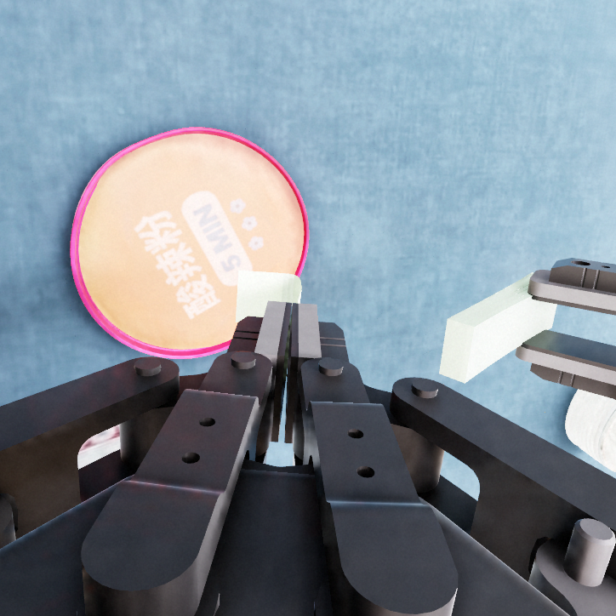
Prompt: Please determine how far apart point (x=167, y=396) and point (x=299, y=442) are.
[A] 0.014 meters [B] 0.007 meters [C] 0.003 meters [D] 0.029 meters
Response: [D]

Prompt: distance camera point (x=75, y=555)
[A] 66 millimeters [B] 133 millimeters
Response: [A]

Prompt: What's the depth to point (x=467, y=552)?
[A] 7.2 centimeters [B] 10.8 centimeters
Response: [A]

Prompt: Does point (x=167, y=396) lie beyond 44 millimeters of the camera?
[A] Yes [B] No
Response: [A]

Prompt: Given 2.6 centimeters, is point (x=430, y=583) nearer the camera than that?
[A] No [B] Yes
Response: [A]

